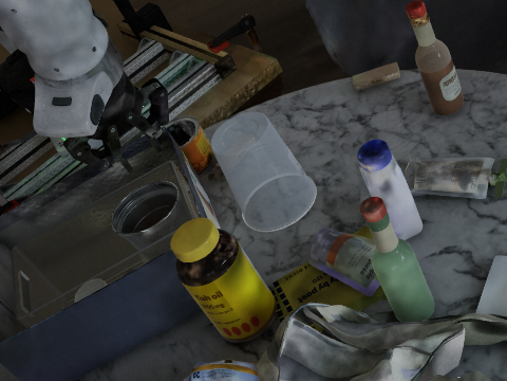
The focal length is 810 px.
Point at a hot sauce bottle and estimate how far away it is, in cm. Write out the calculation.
Location: (442, 76)
Opposite edges: (418, 70), (451, 58)
Apparent size = √((451 - 418)² + (70 - 58)²) = 35 px
True size ≈ 4.9 cm
Distance from the camera = focal length × true size / apparent size = 810 × 4.9 / 35 = 113.4 cm
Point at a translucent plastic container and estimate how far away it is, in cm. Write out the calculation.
Location: (282, 181)
Opposite edges: (222, 123), (294, 223)
Apparent size = √((294 - 222)² + (223 - 123)²) = 123 px
True size ≈ 16.9 cm
Distance from the camera = focal length × true size / apparent size = 810 × 16.9 / 123 = 111.3 cm
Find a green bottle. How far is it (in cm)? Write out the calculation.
Location: (400, 276)
Opposite edges: (378, 278), (417, 261)
Apparent size = √((417 - 378)² + (278 - 261)²) = 43 px
True size ≈ 4.7 cm
Distance from the camera = focal length × true size / apparent size = 810 × 4.7 / 43 = 88.5 cm
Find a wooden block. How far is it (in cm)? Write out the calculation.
Location: (386, 72)
Opposite edges: (352, 84), (399, 69)
Apparent size = √((399 - 352)² + (84 - 69)²) = 49 px
True size ≈ 7.8 cm
Distance from the camera = focal length × true size / apparent size = 810 × 7.8 / 49 = 128.9 cm
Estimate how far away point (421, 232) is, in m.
1.028
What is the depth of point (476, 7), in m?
1.881
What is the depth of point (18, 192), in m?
1.430
